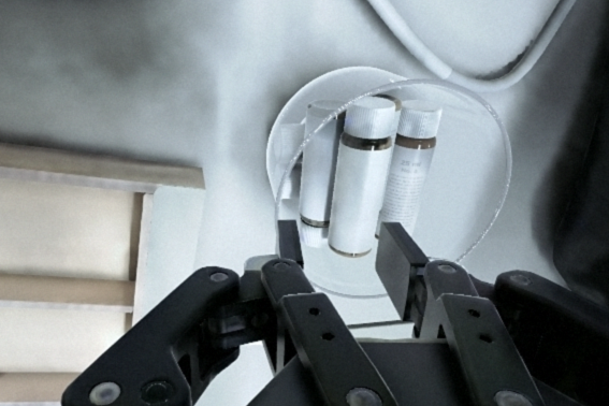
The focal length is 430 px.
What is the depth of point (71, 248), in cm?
26.9
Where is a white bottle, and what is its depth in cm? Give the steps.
Location: (358, 242)
Opposite edges: (333, 192), (381, 198)
Span in the image = sqrt((381 - 333)^2 + (198 - 192)^2) = 48 px
Actual span ≈ 2.3 cm
Distance from the camera = focal length * actual span / span in the image = 430 * 2.3 / 48 = 20.6 cm
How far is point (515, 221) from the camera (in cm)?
31.7
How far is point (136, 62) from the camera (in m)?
0.222
